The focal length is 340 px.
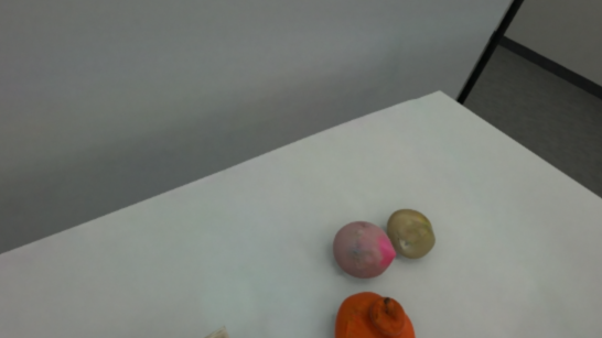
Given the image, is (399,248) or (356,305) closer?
(356,305)

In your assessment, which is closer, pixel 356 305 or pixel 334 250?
pixel 356 305

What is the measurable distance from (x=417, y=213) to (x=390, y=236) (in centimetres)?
5.0

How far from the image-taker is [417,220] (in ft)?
1.47

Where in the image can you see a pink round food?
[369,261]

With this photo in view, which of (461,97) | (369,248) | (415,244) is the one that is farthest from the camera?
(461,97)

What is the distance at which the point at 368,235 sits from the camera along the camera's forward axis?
41.0cm

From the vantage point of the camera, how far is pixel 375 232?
416 millimetres

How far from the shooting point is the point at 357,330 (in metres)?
0.33

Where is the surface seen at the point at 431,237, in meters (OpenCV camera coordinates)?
(0.171, 0.089, 0.440)

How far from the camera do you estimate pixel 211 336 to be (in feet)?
0.86

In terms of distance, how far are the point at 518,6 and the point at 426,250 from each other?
3.332 ft

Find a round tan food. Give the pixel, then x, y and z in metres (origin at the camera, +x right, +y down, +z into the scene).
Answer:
(409, 231), at (0.141, 0.081, 0.438)

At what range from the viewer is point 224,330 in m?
0.27

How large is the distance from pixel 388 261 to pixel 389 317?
0.302ft

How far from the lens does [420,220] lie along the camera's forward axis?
45.1 centimetres

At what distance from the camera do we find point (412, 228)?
0.44 meters

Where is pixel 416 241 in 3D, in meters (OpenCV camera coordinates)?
(0.149, 0.094, 0.435)

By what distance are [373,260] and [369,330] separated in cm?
8.8
